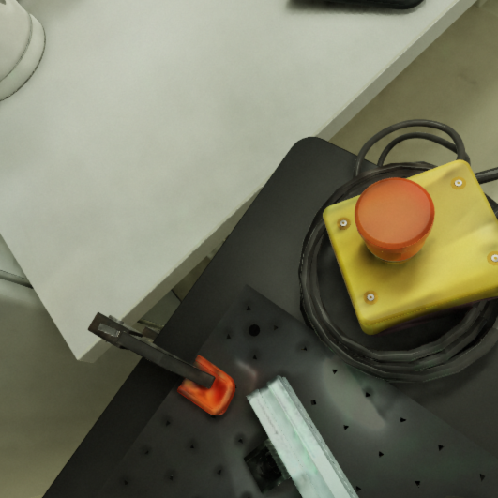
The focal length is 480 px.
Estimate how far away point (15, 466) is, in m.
0.849
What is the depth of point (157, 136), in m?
0.583
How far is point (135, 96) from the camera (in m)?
0.615
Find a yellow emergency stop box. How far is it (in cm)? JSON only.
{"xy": [434, 248], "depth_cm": 27.7}
